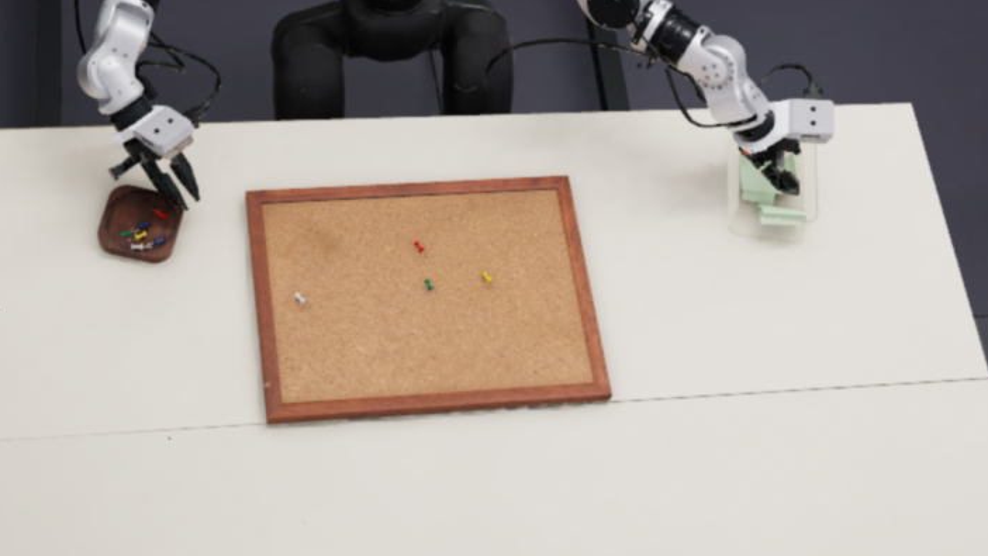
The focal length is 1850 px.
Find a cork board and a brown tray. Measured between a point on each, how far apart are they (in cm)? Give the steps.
Cork board: at (366, 348), depth ≈ 213.4 cm
Brown tray: at (117, 220), depth ≈ 218.2 cm
Gap in the image plane ≈ 33.0 cm
Depth gap = 218.2 - 213.4 = 4.8 cm
Total distance = √(gap in the image plane² + depth gap²) = √(33.0² + 4.8²) = 33.3 cm
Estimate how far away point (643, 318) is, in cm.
221.9
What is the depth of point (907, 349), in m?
2.24
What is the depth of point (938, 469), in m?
2.16
